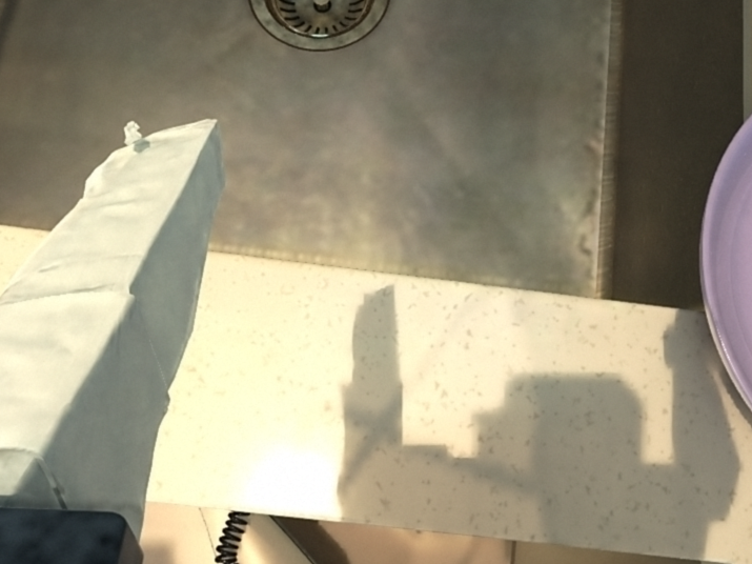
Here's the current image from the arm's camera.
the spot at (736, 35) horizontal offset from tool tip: 13.1 centimetres to the right
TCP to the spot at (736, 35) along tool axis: 24.8 centimetres
